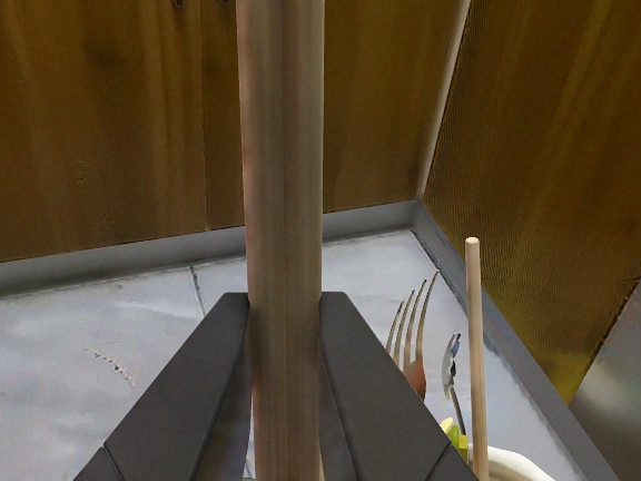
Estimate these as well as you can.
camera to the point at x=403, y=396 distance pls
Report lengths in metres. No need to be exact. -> about 0.08 m
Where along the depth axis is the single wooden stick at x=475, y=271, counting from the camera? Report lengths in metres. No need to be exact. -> about 0.24 m
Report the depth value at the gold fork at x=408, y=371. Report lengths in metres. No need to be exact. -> about 0.24 m
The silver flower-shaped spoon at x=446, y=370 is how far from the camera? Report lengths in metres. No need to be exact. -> about 0.26 m
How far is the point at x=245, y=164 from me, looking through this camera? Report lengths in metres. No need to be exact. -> about 0.08 m
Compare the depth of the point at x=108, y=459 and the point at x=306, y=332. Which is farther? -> the point at x=306, y=332
